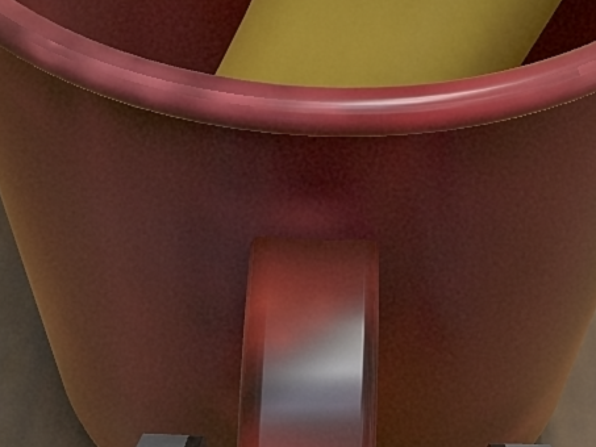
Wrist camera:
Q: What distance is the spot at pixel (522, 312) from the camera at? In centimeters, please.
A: Roughly 15.1 cm from the viewpoint.
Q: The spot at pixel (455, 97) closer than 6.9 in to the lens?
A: Yes.
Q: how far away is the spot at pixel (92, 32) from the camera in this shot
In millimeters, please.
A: Depth: 196 mm.
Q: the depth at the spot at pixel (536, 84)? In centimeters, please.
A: Depth: 11.7 cm.
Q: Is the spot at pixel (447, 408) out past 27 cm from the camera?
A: No.
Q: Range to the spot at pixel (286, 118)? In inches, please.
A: Somewhere near 4.5 in.
